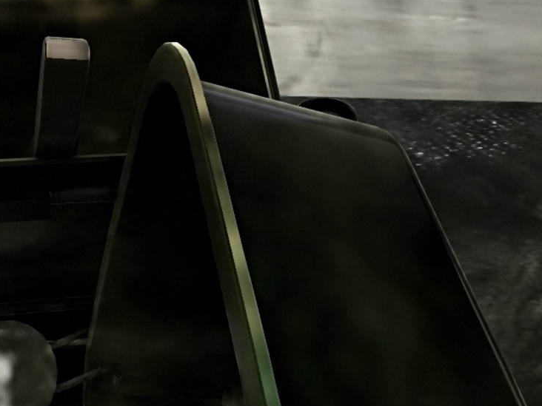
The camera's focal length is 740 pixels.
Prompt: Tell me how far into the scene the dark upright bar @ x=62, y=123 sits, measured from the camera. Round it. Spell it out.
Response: Sixteen centimetres

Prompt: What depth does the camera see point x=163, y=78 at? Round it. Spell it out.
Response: Fourteen centimetres

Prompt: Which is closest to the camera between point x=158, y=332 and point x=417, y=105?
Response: Point x=158, y=332

